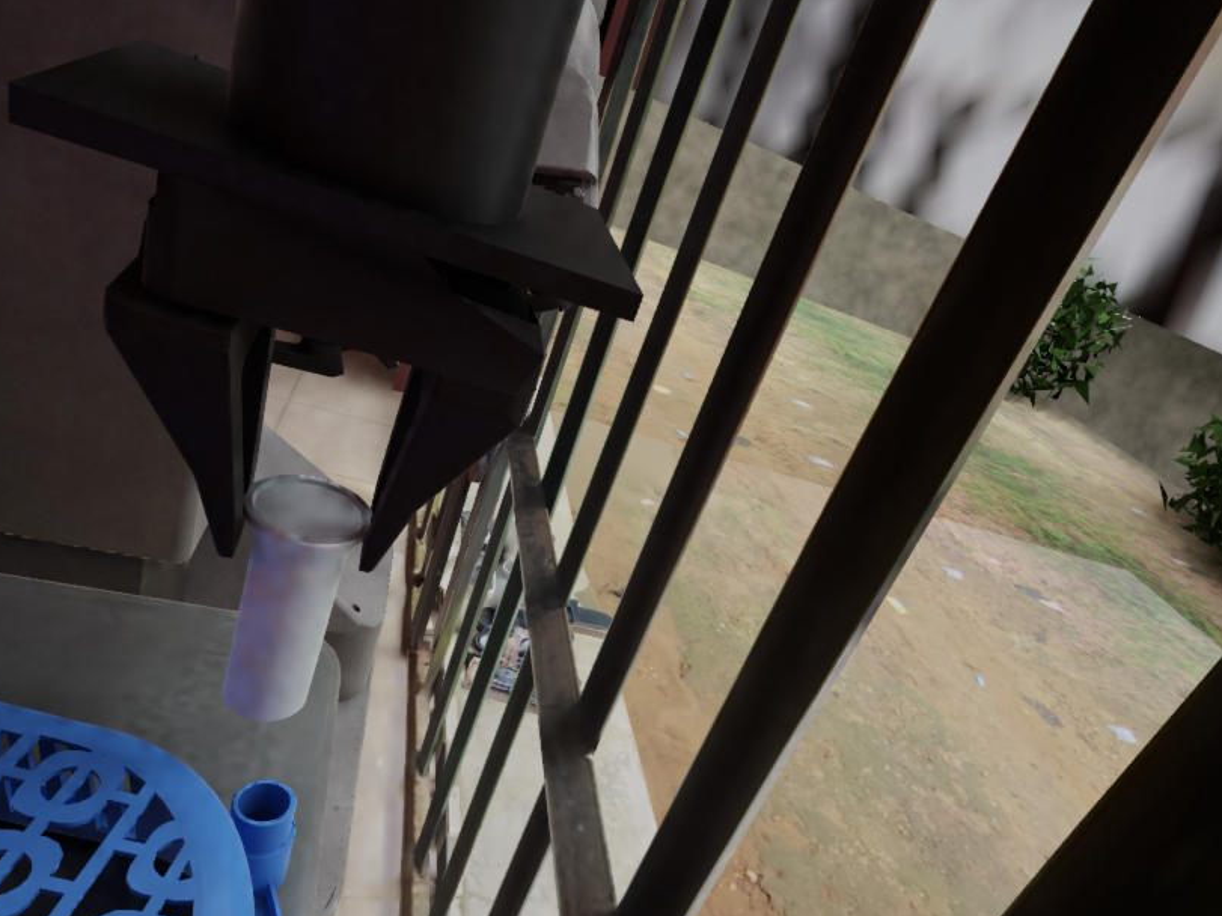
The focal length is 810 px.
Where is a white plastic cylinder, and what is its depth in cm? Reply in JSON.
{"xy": [300, 567], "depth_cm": 20.1}
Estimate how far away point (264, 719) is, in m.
0.225
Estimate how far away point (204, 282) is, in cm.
14.1
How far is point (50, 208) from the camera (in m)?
0.461
